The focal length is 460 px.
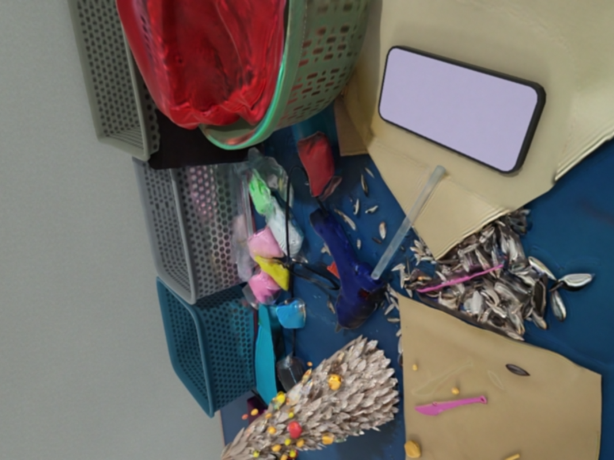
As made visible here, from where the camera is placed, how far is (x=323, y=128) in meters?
0.52

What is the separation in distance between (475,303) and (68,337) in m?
0.81

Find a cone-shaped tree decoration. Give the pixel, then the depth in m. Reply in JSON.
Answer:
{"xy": [364, 378], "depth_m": 0.517}

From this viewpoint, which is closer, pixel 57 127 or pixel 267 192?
pixel 267 192

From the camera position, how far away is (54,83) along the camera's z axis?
77.8 cm

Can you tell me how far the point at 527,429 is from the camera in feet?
1.28

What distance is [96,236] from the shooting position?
2.905 ft

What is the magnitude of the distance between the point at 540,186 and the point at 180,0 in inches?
14.81

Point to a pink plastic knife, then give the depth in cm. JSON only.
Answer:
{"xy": [438, 408], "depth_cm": 47.2}

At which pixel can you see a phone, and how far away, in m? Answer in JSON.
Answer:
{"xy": [469, 119], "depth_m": 0.349}

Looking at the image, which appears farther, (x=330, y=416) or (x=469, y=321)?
(x=330, y=416)

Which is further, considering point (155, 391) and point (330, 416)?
point (155, 391)

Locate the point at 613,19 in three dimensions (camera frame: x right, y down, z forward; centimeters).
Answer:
(17.9, -12.3, 26.3)

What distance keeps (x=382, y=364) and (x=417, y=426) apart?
0.08m

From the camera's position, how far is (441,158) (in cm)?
38.4

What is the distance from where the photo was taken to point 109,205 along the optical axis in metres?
0.88

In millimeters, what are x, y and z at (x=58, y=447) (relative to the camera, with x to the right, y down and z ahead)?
(-511, 448, 954)

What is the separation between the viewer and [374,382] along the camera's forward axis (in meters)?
0.51

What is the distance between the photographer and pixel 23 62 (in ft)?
2.45

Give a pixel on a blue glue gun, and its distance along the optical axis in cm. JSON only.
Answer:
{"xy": [352, 271], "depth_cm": 50.2}

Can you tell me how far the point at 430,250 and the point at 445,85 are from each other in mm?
146
